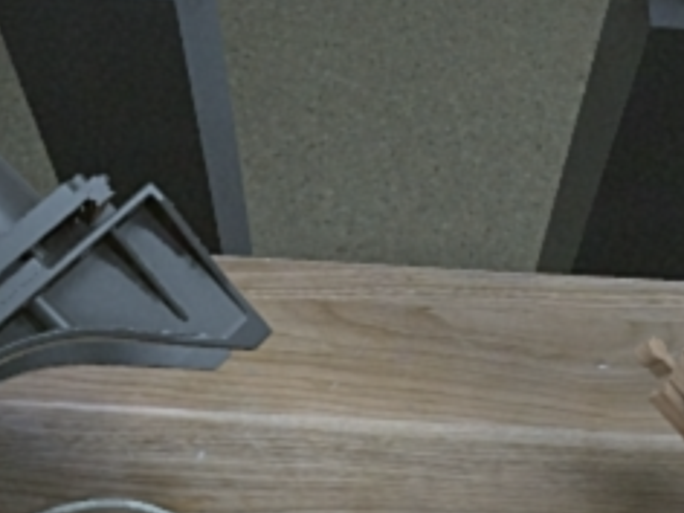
Quick one: point x=146, y=453 or point x=589, y=253, which is farther out from the camera? Answer in JSON.
Answer:
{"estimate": "point x=589, y=253"}
Can you estimate how far point x=146, y=453 is from point x=589, y=253 (cm)? Answer in JSON.
Answer:
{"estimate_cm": 60.0}
Guess how far point x=224, y=328 is from the lens. Use cm. Answer in JSON.
Answer:
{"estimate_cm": 47.5}
